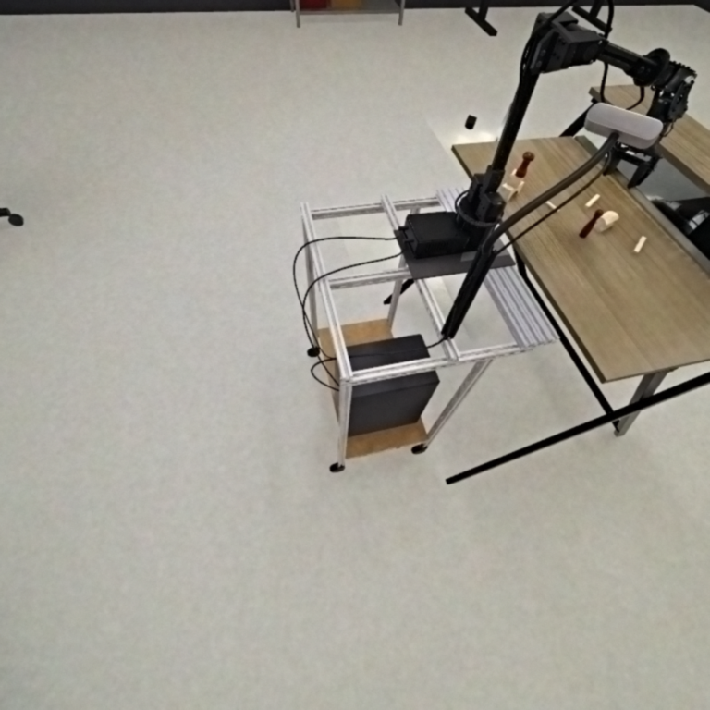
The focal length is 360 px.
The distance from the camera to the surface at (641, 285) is 794 millimeters.
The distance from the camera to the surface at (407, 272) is 805 millimeters.
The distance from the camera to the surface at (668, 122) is 649 millimeters.
